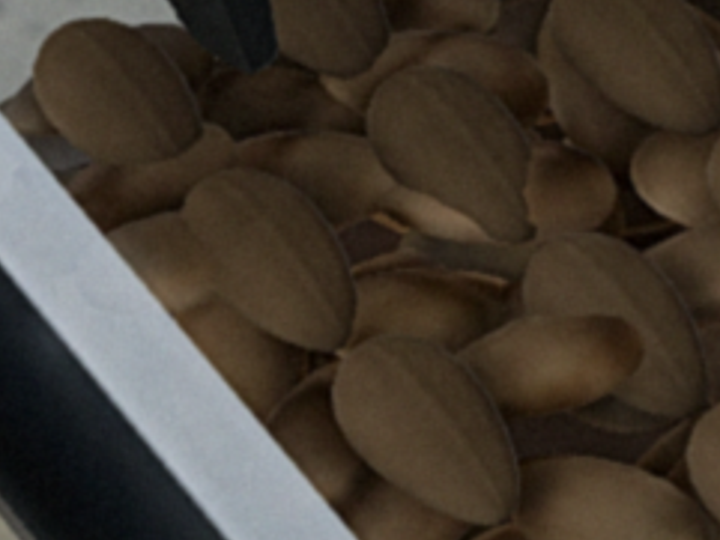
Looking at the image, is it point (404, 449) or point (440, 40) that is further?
point (440, 40)

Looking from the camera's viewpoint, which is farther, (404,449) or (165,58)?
(165,58)

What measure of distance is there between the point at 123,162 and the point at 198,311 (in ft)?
0.063

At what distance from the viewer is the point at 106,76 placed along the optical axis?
0.561 m

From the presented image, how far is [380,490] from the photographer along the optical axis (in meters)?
0.534

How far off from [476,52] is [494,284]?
2.6 centimetres

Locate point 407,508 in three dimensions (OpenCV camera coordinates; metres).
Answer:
(0.005, 0.023, 0.532)

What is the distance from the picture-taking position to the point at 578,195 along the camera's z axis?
0.553 meters

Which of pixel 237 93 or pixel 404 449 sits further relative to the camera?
pixel 237 93

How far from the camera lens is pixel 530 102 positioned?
562mm

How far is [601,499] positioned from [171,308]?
0.157 feet

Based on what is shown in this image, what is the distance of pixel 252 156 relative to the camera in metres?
0.560

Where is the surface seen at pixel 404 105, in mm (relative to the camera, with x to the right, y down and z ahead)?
(4, -16, 556)

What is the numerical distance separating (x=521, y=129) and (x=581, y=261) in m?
0.020

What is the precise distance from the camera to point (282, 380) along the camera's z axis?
547mm

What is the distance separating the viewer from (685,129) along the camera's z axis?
559 millimetres

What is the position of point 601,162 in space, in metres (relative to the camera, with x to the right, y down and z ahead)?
(0.025, -0.011, 0.564)

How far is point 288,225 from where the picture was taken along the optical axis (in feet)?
1.794

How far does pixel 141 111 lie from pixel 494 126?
3.6cm

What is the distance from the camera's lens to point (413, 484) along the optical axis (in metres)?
0.530

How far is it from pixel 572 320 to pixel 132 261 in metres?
0.044
